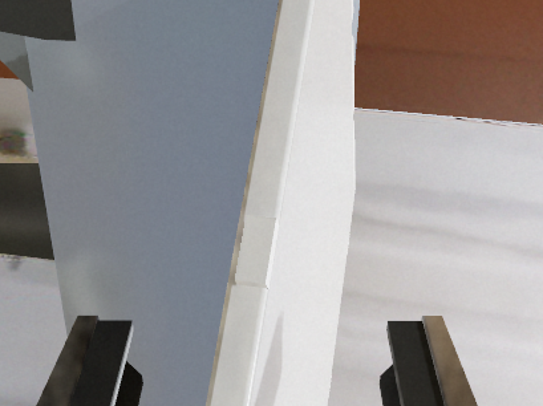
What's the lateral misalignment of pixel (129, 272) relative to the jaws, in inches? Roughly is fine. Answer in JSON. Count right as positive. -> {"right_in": -2}
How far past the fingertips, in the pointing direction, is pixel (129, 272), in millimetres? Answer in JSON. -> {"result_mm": 64}
